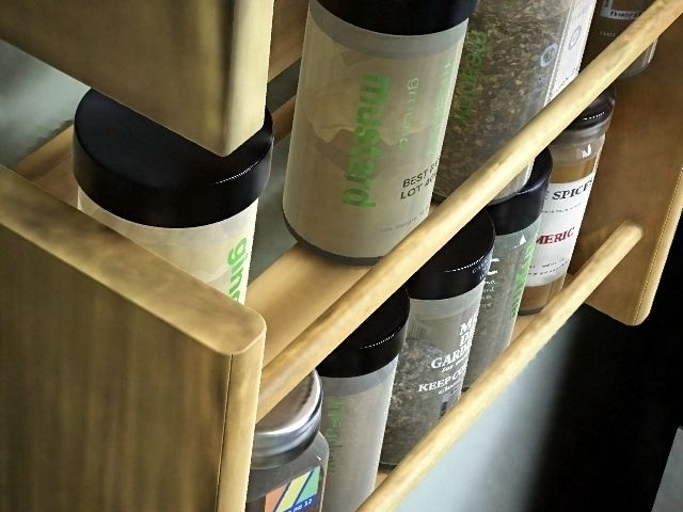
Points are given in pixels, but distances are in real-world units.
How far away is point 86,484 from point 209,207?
0.092 meters

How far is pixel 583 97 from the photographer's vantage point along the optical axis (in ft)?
1.935

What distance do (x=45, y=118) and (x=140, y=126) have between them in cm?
5.8

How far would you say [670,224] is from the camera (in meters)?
0.741

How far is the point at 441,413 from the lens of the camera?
0.674m

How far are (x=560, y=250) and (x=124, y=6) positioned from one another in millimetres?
380

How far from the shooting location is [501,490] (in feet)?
3.643

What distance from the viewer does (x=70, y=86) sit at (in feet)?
1.660

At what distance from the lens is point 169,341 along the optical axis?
435 mm

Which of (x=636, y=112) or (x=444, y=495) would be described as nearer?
(x=636, y=112)

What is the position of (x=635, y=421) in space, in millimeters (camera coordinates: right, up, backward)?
(215, -122, -1355)

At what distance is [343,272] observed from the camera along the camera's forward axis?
1.895 feet

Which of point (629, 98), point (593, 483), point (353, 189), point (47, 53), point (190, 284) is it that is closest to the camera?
point (47, 53)

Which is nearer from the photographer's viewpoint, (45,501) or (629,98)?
(45,501)

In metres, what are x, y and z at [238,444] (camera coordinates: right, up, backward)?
(-0.025, -0.046, -0.452)

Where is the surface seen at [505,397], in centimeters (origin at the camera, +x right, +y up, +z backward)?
(9.1, -7.8, -102.4)

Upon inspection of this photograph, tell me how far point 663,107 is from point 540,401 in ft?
1.353

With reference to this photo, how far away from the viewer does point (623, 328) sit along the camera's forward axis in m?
1.188

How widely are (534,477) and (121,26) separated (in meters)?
0.820

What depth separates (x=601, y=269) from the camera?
28.44 inches

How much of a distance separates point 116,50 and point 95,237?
7.1 centimetres

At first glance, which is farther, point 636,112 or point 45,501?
point 636,112

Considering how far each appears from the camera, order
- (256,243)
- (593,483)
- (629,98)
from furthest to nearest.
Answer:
(593,483), (629,98), (256,243)
